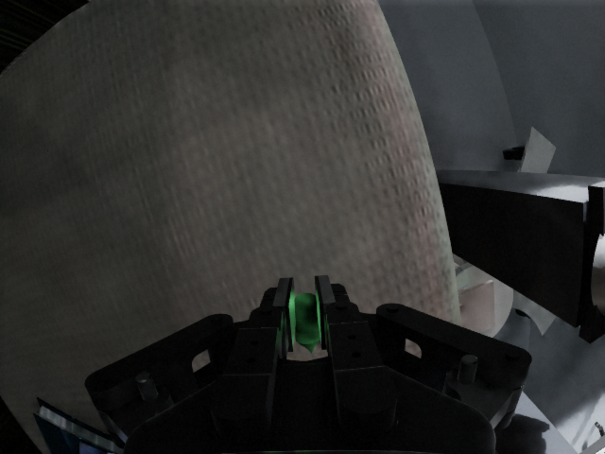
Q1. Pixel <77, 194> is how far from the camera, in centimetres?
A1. around 20.4cm

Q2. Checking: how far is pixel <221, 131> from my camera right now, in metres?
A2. around 0.199m

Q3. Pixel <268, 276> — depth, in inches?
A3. around 8.5in

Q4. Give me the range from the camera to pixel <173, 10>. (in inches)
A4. around 7.1in

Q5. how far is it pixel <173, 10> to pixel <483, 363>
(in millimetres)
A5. around 272mm

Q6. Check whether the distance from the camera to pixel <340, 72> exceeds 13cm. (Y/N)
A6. Y

